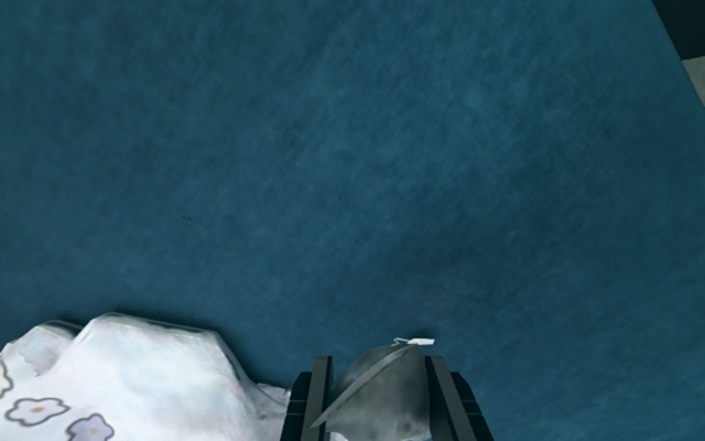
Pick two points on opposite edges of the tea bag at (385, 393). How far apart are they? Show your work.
Actual span ≈ 3.7 cm
Edges: (329, 396), (428, 391)
Apparent span = sqrt((428 - 329)^2 + (396 - 391)^2) = 99 px
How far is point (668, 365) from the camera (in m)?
0.229
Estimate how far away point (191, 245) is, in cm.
18.4
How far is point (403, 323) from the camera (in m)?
0.211
